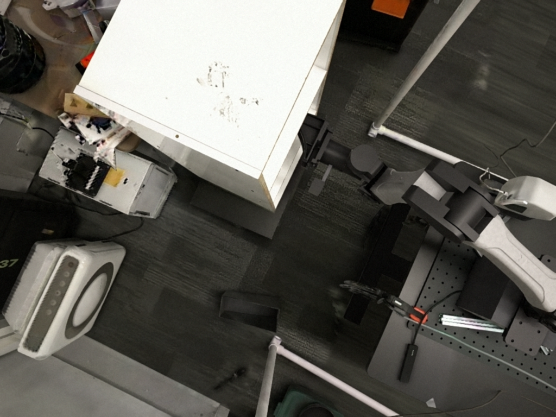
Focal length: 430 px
**Question:** What depth does the camera see pixel (67, 329) at?
**Answer:** Pixel (67, 329) has a depth from the camera of 163 centimeters.

**Question:** Q: distance between the air purifier seen at (80, 275) and the dark open-topped box seen at (232, 301)?
**Answer:** A string stretched from the air purifier seen at (80, 275) to the dark open-topped box seen at (232, 301) would measure 69 centimeters.

**Question:** In this photo, does the air purifier seen at (80, 275) lie less than 300 centimeters from the point the shot was taken from? Write 1 for yes and 0 for no.
**Answer:** 1

